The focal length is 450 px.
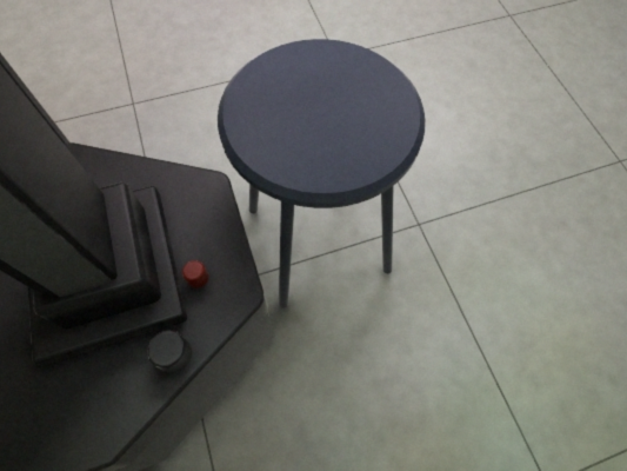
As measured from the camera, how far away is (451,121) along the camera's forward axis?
1.249 meters

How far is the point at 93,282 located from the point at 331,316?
20.86 inches

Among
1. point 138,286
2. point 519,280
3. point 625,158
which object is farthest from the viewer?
point 625,158

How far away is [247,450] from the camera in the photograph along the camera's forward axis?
2.920 ft

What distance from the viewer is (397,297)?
1026 mm

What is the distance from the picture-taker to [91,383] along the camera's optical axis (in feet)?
2.219

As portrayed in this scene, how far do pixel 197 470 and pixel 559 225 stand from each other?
991 mm

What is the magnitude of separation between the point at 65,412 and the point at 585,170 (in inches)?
50.14

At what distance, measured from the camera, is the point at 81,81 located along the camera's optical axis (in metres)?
1.306

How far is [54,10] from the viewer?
143.4cm

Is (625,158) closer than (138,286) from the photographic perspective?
No

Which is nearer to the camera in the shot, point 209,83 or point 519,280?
point 519,280

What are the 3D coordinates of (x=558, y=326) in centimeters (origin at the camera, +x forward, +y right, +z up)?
(99.6, 55.0, -20.5)

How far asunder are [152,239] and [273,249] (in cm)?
37.4

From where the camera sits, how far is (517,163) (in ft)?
3.903

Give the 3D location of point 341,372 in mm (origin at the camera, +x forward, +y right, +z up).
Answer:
(954, 60, -290)

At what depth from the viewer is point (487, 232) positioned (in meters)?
1.099
